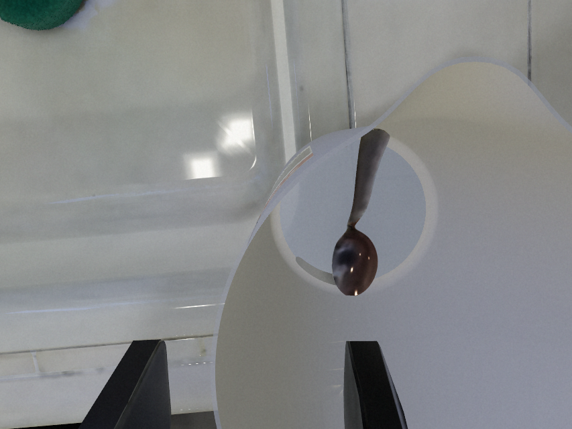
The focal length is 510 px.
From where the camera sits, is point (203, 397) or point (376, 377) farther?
point (203, 397)

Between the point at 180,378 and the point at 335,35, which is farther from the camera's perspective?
the point at 180,378

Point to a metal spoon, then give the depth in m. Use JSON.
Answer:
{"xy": [359, 257], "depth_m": 0.328}

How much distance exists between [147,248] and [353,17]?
0.25 meters

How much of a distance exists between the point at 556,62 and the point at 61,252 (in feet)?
1.32

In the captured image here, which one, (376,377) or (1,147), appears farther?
(1,147)

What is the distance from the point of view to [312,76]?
12.24 inches

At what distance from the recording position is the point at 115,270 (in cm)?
37.7

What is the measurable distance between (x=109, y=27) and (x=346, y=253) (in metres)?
0.34

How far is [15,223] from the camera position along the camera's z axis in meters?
0.52

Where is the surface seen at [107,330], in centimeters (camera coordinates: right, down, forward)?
(-12.0, 7.8, 34.6)

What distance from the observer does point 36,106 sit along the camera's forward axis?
51.0cm

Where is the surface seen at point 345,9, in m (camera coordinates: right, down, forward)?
(0.036, -0.122, 0.304)

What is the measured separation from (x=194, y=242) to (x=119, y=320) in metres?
0.11

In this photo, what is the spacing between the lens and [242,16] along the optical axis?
487mm

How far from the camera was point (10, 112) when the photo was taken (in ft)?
1.68

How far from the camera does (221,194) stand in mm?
519

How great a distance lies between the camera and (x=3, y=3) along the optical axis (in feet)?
1.50
